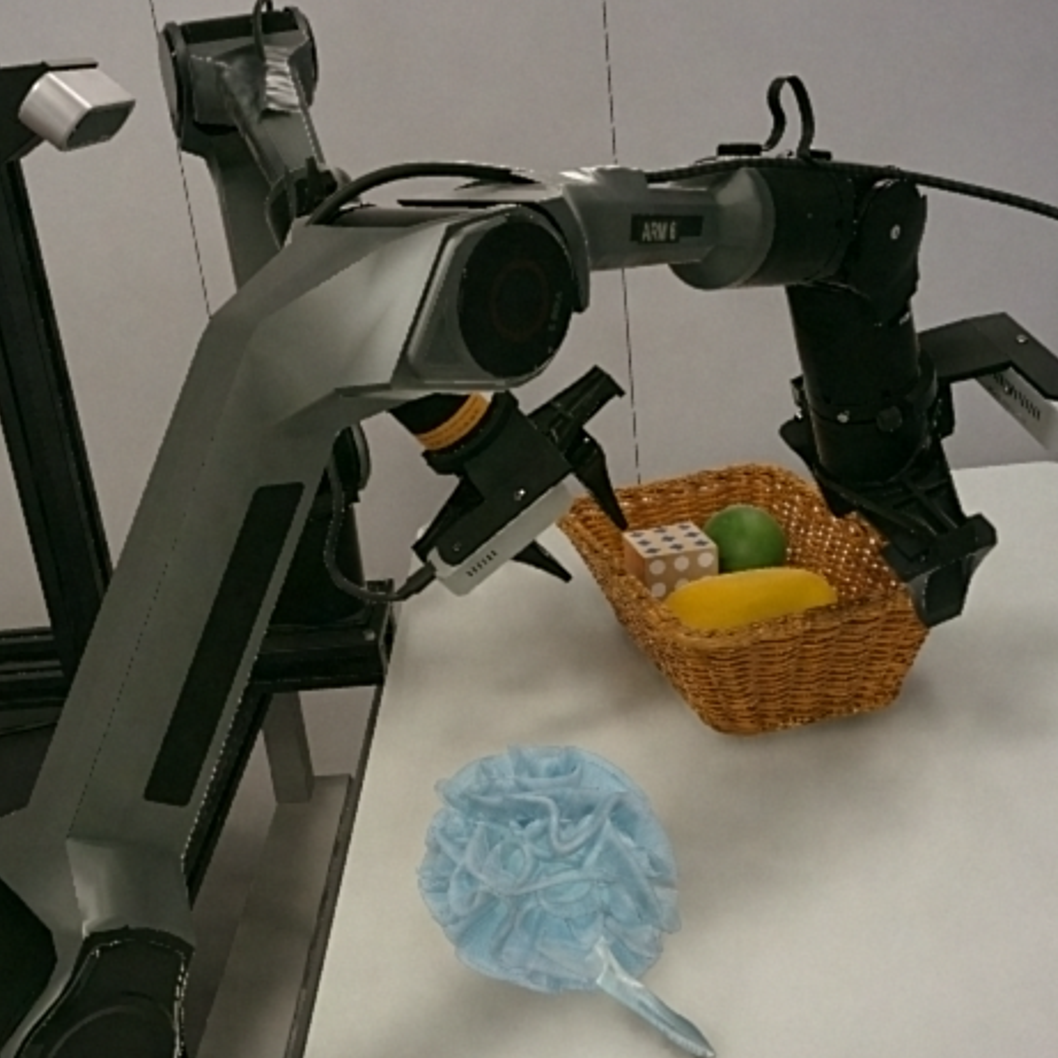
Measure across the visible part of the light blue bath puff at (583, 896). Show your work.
Real size ≈ 11.1 cm
Edge pixels: (547, 993), (628, 777)
Size in pixels = √((628 − 547)² + (993 − 777)²) = 231 px
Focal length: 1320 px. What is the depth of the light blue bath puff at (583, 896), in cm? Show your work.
Depth = focal length × real size ÷ size in pixels = 1320 × 11.1 ÷ 231 = 63.4 cm
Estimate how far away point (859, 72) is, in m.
1.15
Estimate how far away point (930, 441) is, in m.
0.70
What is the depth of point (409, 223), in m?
0.46
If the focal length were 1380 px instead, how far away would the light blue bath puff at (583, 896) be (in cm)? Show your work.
Depth = focal length × real size ÷ size in pixels = 1380 × 11.1 ÷ 231 = 66.3 cm
